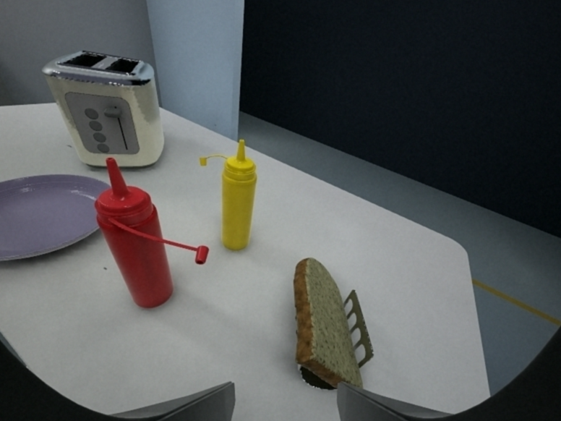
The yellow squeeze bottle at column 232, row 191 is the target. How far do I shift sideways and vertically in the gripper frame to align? 0.074 m left / 0.078 m up
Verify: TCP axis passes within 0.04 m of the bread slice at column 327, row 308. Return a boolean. false
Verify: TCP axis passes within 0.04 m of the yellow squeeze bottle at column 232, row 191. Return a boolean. false
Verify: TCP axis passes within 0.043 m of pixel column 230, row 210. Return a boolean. false
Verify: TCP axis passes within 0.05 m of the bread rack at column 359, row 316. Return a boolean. false
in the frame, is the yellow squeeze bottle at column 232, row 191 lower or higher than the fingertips higher
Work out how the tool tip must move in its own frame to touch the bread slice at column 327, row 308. 0.045 m right / 0.051 m down / 0.142 m forward
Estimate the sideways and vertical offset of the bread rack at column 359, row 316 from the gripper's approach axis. 0.087 m right / 0.068 m down
